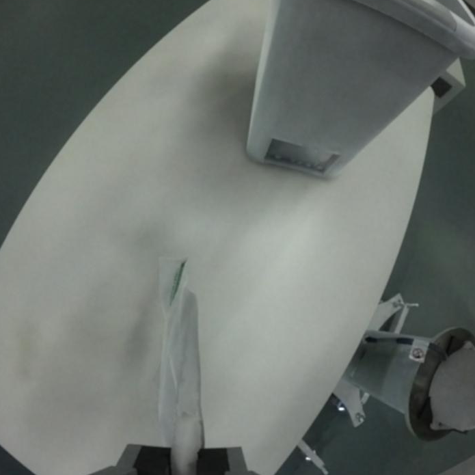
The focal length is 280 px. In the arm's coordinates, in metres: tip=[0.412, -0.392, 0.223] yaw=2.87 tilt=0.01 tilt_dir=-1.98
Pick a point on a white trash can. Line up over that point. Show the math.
White trash can: at (392, 34)
Where the gripper would land: (200, 338)
Gap right in the image ≈ 0.149 m
Gap up in the image ≈ 0.247 m
Image right, in the arm's axes = (cos(yaw), sin(yaw)) = (cos(2.87), sin(2.87)) = (-0.963, 0.268)
Image up, in the arm's axes = (-sin(yaw), cos(yaw)) = (-0.268, -0.963)
Move = gap right * image right + gap up * image up = 0.149 * (-0.963, 0.268) + 0.247 * (-0.268, -0.963) = (-0.210, -0.198) m
Target = tip + move = (0.412, -0.392) + (-0.210, -0.198) = (0.202, -0.590) m
Distance to move = sqrt((-0.210)^2 + (-0.198)^2) = 0.289 m
Lined up before moving (within 0.02 m)? 0.289 >= 0.02, so no
